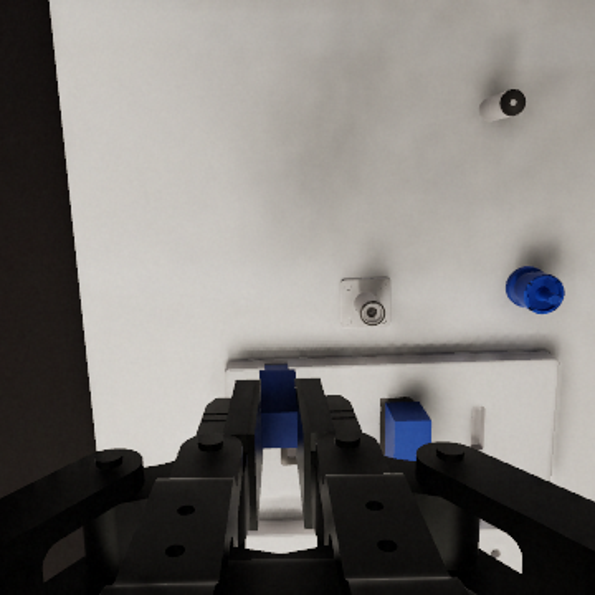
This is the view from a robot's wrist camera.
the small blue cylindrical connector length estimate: 19 mm
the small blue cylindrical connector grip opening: 13 mm
